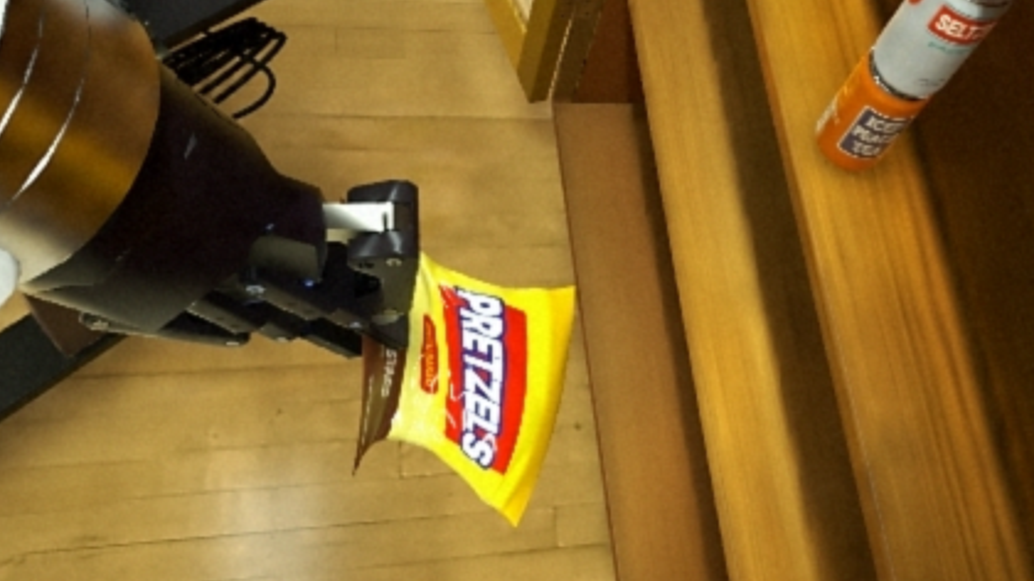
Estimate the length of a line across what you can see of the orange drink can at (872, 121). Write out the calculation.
True size ≈ 5.6 cm
Endpoints: (837, 93), (896, 139)
Size in pixels = √((896 − 837)² + (139 − 93)²) = 75 px
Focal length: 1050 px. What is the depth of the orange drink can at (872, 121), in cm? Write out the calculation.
Distance = focal length × true size ÷ size in pixels = 1050 × 5.6 ÷ 75 = 78.4 cm
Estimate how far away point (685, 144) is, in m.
1.202
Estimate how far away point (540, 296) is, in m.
0.491
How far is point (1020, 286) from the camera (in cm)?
84.3
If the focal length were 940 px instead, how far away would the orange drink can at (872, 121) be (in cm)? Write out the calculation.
Distance = focal length × true size ÷ size in pixels = 940 × 5.6 ÷ 75 = 70.2 cm
